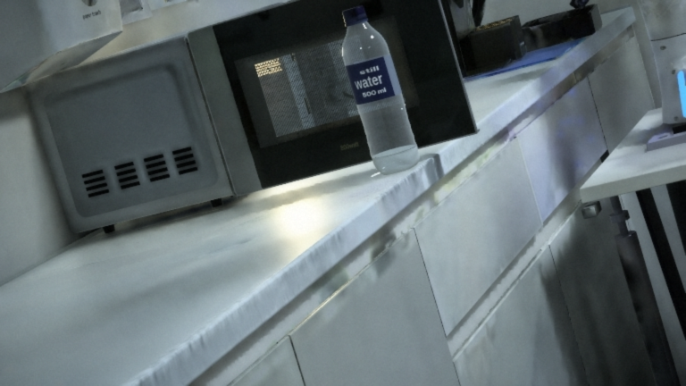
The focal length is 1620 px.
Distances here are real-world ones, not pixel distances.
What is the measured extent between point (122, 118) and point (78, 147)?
0.09 m

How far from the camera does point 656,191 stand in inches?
139.97

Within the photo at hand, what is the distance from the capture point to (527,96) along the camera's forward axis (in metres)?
2.73

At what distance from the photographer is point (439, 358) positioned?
6.766 feet

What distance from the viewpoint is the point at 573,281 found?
2746mm

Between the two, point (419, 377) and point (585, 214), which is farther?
point (585, 214)

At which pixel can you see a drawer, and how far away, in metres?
(464, 240), 2.260 metres

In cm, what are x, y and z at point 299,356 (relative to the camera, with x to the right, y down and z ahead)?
(-4.5, 16.9, 168.0)

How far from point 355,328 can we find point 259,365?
259 mm

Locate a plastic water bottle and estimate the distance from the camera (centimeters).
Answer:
(359, 56), 212.0 centimeters

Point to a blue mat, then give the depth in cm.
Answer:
(540, 55), 314.4 cm

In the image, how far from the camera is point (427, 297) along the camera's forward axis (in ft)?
6.79

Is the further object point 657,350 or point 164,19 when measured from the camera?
point 164,19

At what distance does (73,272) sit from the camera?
83.55 inches

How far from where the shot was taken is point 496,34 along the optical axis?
3204 millimetres

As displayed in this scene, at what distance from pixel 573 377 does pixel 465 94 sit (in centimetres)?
64.6

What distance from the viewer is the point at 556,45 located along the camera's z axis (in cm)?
327.1

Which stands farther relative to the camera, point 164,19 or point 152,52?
point 164,19

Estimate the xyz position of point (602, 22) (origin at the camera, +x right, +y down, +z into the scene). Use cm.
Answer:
(56.8, -37.3, 354.1)

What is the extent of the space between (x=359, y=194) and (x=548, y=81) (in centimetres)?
91.6
